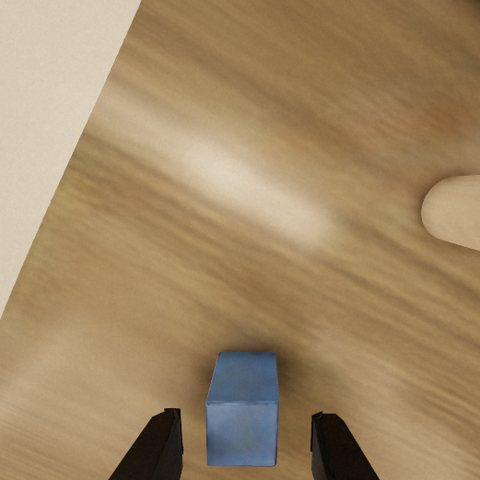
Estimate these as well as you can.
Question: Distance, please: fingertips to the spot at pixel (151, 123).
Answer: 13 cm.

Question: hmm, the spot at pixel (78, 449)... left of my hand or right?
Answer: Left.

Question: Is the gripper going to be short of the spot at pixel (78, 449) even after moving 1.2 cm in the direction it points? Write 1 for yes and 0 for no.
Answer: 1

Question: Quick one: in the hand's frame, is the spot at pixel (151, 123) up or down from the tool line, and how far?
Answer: 12 cm up.

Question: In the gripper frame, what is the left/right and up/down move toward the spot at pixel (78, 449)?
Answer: 9 cm left, 4 cm down.

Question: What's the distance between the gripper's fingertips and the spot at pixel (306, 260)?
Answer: 8 cm.

